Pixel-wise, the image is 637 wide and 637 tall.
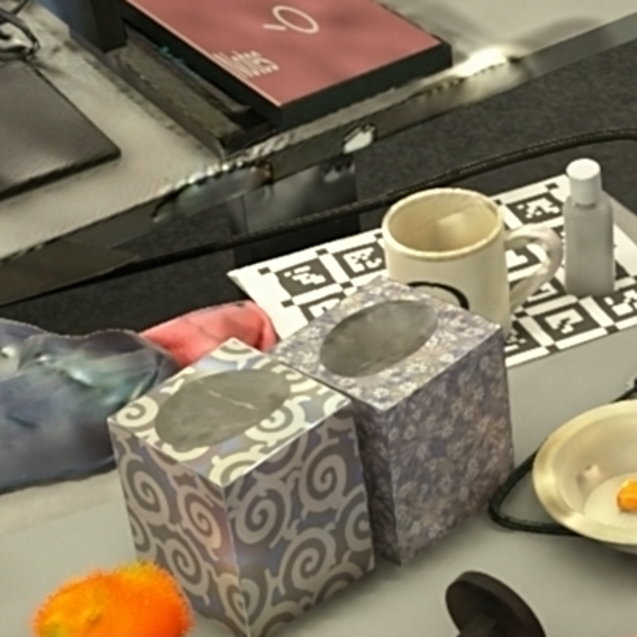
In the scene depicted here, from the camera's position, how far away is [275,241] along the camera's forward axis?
252.4cm

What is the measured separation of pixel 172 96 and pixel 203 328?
34.1cm

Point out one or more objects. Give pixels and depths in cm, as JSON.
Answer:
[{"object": "grey swirl tissue box", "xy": [267, 450], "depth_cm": 177.0}, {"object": "monitor", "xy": [42, 142], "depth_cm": 234.9}]

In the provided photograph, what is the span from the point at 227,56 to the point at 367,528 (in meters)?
0.64

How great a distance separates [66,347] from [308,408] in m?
0.32

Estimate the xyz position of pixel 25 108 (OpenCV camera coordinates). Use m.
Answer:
(-0.243, -0.174, 2.398)

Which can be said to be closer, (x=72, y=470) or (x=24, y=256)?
(x=72, y=470)

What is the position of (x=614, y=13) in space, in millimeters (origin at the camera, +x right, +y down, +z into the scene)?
(252, -260, 2465)

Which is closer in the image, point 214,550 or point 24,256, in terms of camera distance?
point 214,550

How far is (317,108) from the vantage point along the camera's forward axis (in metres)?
2.32

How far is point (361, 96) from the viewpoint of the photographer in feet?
7.68

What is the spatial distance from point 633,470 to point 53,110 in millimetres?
688

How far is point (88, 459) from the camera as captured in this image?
1.99 m

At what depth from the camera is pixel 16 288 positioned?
2.19 metres

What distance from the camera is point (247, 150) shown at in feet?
7.67

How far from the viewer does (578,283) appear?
2.11 metres

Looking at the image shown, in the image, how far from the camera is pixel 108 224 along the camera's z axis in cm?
227.5
